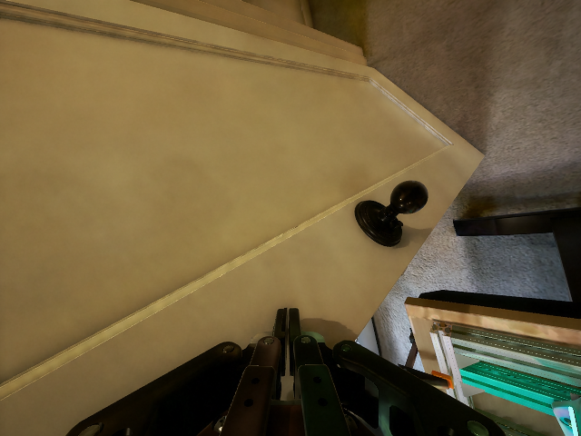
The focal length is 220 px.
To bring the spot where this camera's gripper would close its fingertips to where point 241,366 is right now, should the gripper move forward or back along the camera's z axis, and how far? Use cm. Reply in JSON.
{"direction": "back", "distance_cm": 5.4}

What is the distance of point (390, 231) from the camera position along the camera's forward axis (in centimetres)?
26.7

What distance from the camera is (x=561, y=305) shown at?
15.02 inches

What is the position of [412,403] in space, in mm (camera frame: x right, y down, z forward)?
(41, 62, 73)

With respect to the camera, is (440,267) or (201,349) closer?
(201,349)

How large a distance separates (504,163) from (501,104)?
0.690 ft

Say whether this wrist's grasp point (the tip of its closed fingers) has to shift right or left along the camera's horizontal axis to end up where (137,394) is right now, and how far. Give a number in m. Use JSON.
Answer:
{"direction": "left", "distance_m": 0.051}

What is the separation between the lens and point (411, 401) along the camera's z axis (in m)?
0.073

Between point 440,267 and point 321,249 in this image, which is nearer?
point 321,249

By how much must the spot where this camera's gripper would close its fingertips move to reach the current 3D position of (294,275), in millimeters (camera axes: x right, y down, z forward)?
(5, -23, 34)

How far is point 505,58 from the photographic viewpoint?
0.738 m

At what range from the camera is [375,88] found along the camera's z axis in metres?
0.820

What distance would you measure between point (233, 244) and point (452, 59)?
110.4 centimetres

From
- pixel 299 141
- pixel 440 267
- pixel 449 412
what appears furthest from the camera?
pixel 440 267

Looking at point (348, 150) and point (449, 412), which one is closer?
point (449, 412)

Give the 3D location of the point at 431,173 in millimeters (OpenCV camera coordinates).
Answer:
(305, -95, 474)

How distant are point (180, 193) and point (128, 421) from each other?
169mm

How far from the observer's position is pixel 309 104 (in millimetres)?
459

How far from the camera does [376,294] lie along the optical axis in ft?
0.686

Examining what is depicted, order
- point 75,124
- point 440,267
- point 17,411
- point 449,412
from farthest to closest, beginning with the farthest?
point 440,267, point 75,124, point 17,411, point 449,412

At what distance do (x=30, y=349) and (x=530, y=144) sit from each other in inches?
47.65

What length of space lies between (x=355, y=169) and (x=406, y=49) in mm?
897

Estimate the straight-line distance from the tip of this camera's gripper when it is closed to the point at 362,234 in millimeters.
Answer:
144

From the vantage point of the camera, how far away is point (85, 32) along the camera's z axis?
0.290 metres

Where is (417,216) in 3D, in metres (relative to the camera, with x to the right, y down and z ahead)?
(0.193, -0.002, 0.334)

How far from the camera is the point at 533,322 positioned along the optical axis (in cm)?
36.3

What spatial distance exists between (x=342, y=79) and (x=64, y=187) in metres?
0.759
